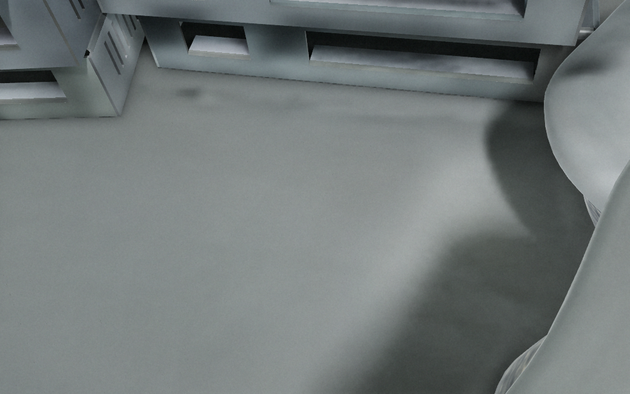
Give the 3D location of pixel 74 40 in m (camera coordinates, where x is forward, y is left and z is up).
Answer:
(0.177, 0.067, 0.043)

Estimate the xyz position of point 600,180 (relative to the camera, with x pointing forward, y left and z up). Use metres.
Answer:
(0.133, -0.060, 0.003)

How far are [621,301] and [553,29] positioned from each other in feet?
0.353

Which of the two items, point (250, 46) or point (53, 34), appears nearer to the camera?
point (53, 34)

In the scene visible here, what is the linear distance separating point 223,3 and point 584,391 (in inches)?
5.71

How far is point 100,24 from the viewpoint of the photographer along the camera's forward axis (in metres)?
0.192

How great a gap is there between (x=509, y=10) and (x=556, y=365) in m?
0.116

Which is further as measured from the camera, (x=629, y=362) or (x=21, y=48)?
(x=21, y=48)

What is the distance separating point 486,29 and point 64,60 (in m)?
0.116

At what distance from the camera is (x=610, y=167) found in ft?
0.425

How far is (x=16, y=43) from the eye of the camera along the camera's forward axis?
0.576ft

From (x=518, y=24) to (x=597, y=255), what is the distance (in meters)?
0.099

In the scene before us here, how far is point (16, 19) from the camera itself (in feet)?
0.547

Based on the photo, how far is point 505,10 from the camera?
0.165m

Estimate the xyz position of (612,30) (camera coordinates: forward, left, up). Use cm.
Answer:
(15.0, -7.0, 3.9)

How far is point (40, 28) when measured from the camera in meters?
0.169

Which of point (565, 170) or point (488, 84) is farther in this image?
point (488, 84)

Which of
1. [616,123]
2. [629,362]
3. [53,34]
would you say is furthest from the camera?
[53,34]

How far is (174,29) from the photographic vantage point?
201 mm

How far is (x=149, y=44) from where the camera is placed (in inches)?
8.23

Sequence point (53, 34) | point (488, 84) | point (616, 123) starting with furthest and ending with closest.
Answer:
1. point (488, 84)
2. point (53, 34)
3. point (616, 123)

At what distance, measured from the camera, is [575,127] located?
0.137 metres
